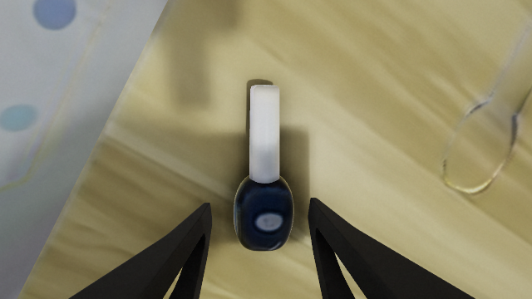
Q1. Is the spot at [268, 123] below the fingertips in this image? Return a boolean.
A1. False.

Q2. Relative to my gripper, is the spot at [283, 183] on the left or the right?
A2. Right.

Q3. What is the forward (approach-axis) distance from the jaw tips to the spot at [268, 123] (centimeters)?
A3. ~1.2 centimeters.

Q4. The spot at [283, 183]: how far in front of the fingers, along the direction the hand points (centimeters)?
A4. ~0.7 centimeters.

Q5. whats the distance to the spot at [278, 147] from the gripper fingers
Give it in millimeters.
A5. ~34 millimeters.

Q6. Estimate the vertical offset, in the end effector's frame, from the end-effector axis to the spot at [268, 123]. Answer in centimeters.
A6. Up by 4.3 centimeters.

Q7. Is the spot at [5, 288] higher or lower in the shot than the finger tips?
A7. Lower.

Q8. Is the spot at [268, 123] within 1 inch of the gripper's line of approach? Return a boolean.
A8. False

